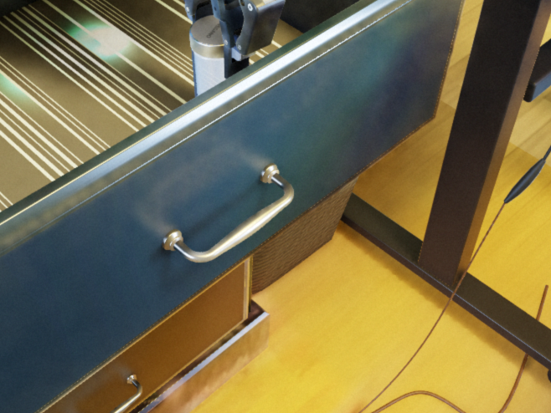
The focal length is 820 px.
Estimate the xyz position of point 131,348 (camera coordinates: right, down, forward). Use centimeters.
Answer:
(-20.3, 20.1, 114.9)

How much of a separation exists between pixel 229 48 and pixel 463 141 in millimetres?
713

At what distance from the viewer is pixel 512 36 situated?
1.120m

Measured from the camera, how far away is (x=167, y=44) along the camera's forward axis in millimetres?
819

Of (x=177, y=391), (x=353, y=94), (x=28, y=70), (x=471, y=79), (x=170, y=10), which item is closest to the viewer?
(x=353, y=94)

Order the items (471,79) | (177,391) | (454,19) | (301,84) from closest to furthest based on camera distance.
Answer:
(301,84), (454,19), (471,79), (177,391)

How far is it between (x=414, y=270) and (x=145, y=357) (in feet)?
1.939

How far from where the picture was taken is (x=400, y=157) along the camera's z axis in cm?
185.0

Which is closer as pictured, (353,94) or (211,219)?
(211,219)

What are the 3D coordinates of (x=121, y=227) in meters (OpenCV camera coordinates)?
(-0.098, 0.014, 0.520)

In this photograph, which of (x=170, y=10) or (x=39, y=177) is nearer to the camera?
(x=39, y=177)

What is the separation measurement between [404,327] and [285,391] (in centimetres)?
26.6

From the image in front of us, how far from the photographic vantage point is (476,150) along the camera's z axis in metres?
1.282

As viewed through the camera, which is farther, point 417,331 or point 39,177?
point 417,331

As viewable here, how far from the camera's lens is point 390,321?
5.082 feet

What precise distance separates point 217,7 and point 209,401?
0.933m

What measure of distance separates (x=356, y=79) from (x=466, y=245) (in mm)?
857

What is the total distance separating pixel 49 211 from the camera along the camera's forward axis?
462 millimetres

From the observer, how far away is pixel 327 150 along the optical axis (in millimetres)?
672

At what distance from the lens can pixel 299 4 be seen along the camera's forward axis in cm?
82.2

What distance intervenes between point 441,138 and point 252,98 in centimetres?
141.2

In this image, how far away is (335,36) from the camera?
0.584m

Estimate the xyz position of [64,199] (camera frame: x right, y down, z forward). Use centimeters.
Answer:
(-12.2, -0.4, 46.7)
